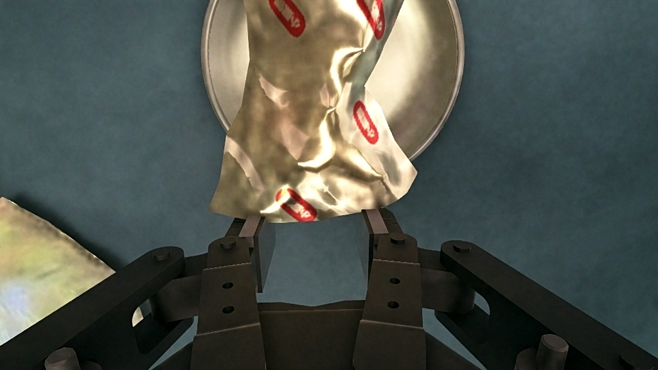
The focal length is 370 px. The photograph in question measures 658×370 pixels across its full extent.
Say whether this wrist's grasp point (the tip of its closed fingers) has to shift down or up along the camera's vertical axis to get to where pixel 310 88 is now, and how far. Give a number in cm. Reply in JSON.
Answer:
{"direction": "up", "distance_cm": 5.1}

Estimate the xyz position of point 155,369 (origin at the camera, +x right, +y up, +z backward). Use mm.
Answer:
(-33, -36, -71)

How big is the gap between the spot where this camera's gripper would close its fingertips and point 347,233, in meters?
0.073

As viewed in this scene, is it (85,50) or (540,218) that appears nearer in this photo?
(85,50)

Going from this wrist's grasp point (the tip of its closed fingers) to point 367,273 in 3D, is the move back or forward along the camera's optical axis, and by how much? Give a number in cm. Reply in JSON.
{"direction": "back", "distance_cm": 2.5}

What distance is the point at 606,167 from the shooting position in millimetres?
222

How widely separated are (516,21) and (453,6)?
0.146 feet

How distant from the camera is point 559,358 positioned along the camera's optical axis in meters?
0.074

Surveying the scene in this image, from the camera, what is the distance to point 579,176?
8.76 inches

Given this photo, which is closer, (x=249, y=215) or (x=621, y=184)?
(x=249, y=215)

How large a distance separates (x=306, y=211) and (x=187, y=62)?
123 millimetres

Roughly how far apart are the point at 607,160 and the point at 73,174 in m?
0.316

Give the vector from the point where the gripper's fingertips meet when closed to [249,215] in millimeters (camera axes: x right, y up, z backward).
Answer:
(-24, 5, 17)

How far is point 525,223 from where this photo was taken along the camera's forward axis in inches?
8.95

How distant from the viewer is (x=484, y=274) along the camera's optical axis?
98 mm

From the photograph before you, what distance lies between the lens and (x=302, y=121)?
0.430 feet

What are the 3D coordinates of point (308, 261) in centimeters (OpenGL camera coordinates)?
(-1.3, -4.8, -22.9)

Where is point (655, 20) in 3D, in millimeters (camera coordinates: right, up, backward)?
(182, 92, -206)

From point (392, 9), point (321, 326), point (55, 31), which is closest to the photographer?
point (321, 326)

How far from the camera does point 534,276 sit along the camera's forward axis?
0.769ft

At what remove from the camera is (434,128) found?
0.198 meters

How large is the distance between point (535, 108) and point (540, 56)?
2.9 cm

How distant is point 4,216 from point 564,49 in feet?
1.067

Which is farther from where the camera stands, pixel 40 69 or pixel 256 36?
pixel 40 69

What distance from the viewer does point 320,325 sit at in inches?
3.21

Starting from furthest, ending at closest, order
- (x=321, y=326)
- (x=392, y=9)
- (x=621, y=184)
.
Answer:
(x=621, y=184) > (x=392, y=9) > (x=321, y=326)

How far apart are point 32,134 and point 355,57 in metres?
0.198
